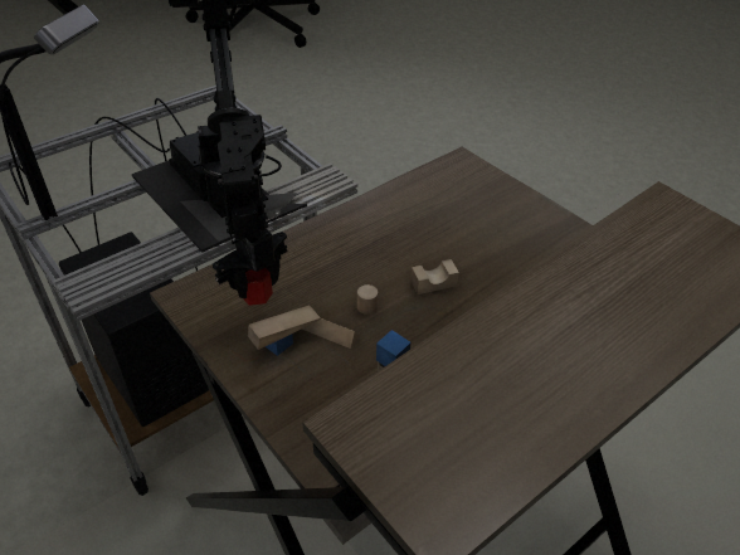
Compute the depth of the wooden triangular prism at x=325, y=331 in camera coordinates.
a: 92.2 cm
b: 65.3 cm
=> a
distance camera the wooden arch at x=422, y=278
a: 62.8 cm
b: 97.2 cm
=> b
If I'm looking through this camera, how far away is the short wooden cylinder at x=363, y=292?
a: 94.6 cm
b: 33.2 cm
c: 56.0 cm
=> a
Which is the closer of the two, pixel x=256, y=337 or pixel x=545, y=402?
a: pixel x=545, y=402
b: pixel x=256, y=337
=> a
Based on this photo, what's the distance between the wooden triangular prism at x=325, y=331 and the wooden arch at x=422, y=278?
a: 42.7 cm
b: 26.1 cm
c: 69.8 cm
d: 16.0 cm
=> d
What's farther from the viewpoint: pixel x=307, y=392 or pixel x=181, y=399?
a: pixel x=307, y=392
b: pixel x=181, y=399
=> b
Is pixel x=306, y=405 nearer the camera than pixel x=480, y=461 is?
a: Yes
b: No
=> b
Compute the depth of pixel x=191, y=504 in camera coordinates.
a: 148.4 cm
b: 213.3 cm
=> a
